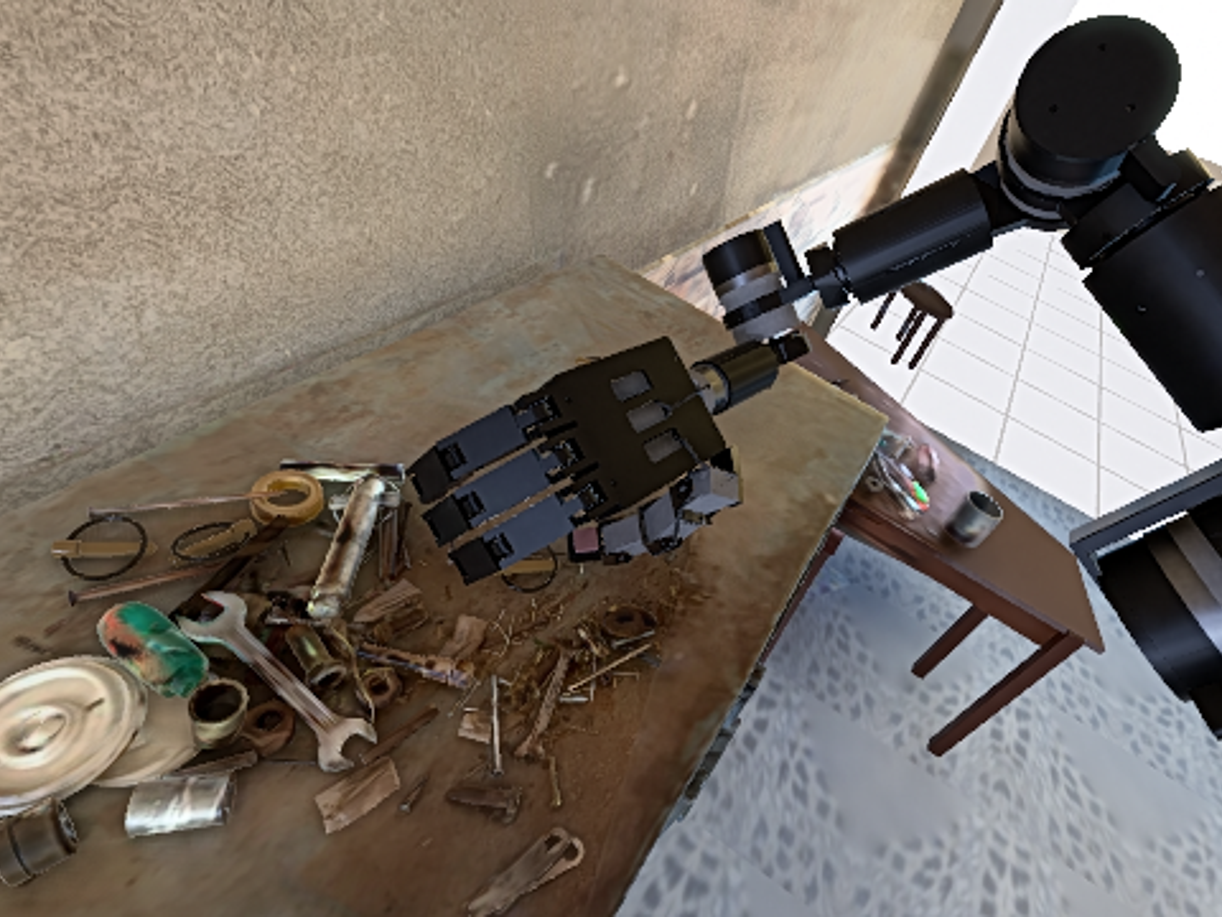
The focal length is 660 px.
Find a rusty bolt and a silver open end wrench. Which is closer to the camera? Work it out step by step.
Rusty bolt: at (449, 668), depth: about 46.7 cm
Silver open end wrench: at (332, 745), depth: about 42.0 cm
Comparison: 42.0 < 46.7
Closer: silver open end wrench
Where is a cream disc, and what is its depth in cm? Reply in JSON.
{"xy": [126, 742], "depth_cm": 38.4}
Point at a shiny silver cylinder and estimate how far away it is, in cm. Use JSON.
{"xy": [171, 793], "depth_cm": 36.1}
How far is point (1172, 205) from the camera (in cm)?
46.5
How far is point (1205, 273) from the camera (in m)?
0.442
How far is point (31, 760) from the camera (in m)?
0.367
